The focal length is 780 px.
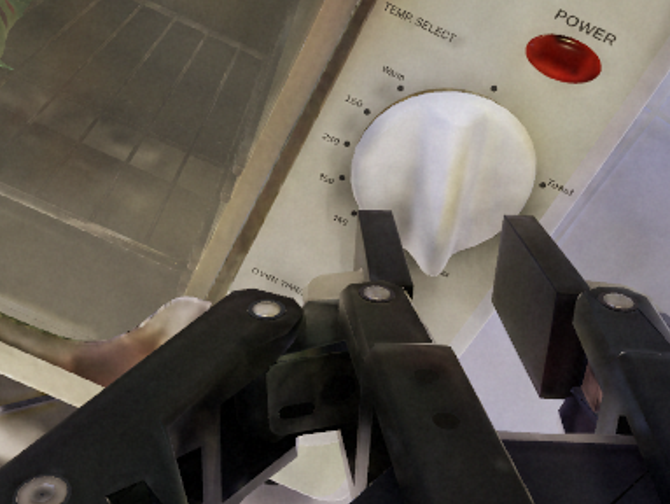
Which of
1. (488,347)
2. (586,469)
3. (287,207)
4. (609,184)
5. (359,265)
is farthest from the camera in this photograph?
(609,184)

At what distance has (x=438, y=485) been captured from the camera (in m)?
0.08

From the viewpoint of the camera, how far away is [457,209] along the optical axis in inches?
6.73

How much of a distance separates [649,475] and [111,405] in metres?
0.07

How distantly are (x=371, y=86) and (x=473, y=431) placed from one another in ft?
0.33

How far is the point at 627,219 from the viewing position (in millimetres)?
431

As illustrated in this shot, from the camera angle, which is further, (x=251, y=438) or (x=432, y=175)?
(x=432, y=175)

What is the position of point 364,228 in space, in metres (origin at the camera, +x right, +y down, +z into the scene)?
(0.006, -0.005, 0.161)

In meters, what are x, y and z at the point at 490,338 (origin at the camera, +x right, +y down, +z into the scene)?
(0.078, 0.043, 0.412)

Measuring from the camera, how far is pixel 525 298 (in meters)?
0.16

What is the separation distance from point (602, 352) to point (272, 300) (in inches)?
1.94

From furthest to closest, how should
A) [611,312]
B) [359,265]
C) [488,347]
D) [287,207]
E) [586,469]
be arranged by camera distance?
[488,347], [287,207], [359,265], [611,312], [586,469]

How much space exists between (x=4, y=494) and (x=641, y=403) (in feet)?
0.25

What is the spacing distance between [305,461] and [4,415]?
0.10 meters

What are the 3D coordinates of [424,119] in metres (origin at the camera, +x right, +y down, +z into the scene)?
(0.019, -0.029, 0.170)

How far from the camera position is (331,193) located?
189 millimetres

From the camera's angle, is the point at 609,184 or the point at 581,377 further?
the point at 609,184

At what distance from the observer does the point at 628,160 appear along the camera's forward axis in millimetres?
427

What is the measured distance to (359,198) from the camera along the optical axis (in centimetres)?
18.3

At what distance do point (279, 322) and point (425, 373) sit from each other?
0.03 meters

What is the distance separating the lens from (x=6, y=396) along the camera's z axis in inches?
9.83

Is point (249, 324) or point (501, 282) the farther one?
point (501, 282)

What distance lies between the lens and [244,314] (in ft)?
0.40
